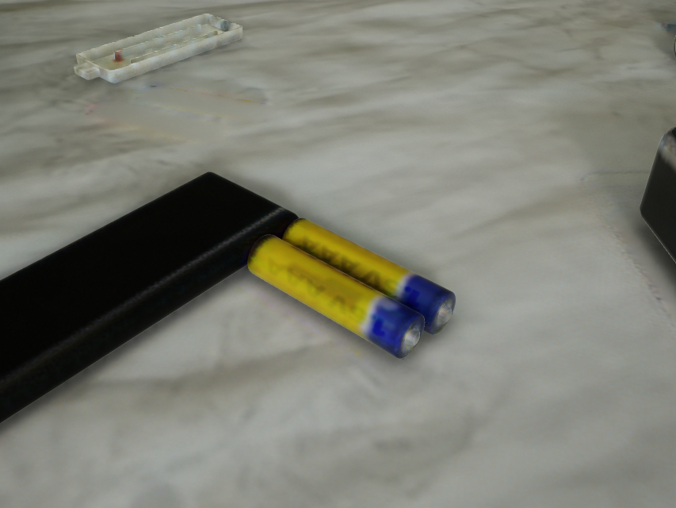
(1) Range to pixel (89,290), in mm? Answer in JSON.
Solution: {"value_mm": 159}
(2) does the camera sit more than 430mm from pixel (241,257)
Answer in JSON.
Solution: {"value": false}
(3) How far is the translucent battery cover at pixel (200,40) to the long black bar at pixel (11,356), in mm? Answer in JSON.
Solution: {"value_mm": 170}
